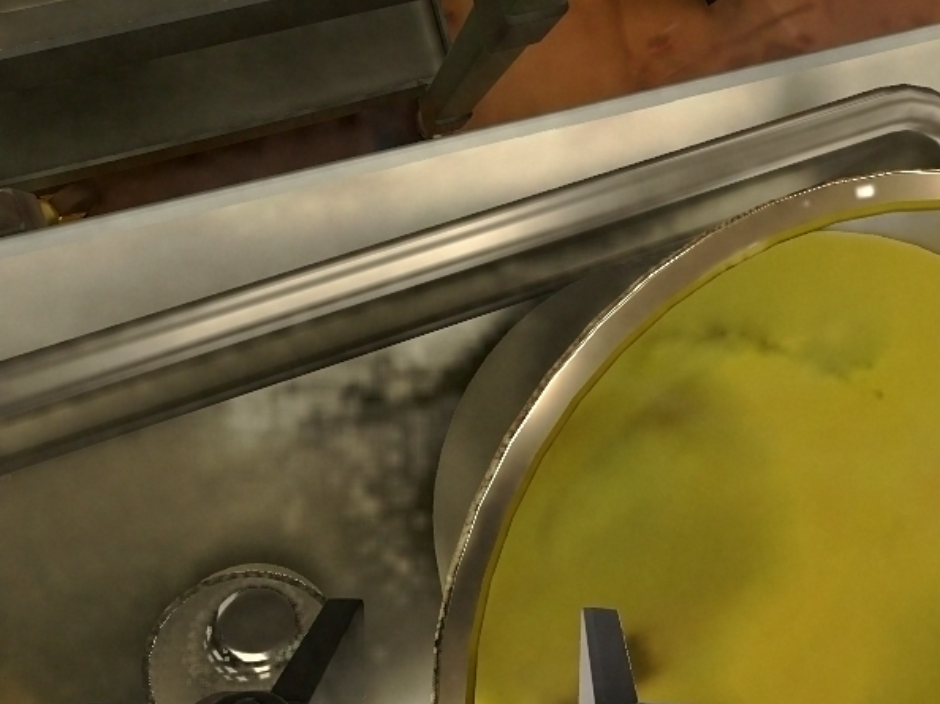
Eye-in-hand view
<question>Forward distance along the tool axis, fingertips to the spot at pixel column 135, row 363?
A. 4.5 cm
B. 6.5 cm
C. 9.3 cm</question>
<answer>A.</answer>
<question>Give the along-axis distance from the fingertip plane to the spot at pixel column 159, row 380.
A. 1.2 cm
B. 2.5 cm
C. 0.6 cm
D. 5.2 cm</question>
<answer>D.</answer>
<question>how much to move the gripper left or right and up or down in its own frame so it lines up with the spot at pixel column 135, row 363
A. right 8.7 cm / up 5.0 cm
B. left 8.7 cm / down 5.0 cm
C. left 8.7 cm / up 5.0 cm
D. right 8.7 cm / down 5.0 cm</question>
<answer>C.</answer>
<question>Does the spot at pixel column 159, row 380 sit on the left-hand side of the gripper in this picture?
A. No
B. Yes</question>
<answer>B.</answer>
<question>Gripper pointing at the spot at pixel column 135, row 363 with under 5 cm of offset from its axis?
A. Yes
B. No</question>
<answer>B.</answer>
